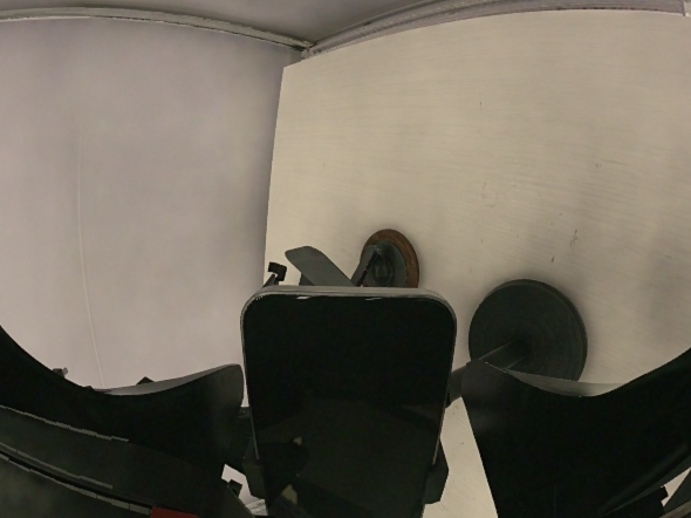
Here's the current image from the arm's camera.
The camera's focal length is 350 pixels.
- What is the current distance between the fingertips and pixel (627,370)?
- 226 millimeters
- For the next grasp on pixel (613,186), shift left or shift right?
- right
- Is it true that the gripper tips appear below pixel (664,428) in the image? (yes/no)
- no
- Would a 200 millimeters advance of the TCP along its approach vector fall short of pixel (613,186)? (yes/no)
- no
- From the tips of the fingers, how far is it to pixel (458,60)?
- 318 millimeters
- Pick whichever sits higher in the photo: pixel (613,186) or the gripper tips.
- pixel (613,186)
